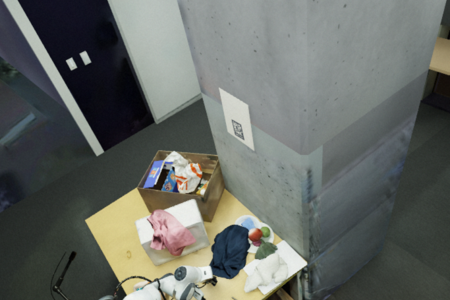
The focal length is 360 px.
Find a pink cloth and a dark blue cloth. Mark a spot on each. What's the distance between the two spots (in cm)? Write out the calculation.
Pink cloth: pixel (174, 232), depth ≈ 195.5 cm
Dark blue cloth: pixel (234, 235), depth ≈ 209.3 cm
Offset in the image plane ≈ 35.1 cm
Depth offset = 209.3 − 195.5 = 13.8 cm
Straight-line distance = √(offset in the image plane² + depth offset²) = √(35.1² + 13.8²) = 37.7 cm
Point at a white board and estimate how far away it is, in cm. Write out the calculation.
Pixel: (296, 264)
Edge pixels: (277, 244), (297, 272)
Size in the image = √((297 − 277)² + (272 − 244)²) = 34 px
Actual size ≈ 19.6 cm
Distance = focal length × actual size ÷ size in the image = 360 × 19.6 ÷ 34 = 207.5 cm
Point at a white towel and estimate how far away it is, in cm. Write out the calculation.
Pixel: (273, 266)
Edge pixels: (247, 277), (287, 264)
Size in the image = √((287 − 247)² + (277 − 264)²) = 42 px
Actual size ≈ 23.3 cm
Distance = focal length × actual size ÷ size in the image = 360 × 23.3 ÷ 42 = 199.7 cm
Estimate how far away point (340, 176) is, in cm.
166.2
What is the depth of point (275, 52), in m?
1.198
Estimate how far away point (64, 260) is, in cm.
330.3
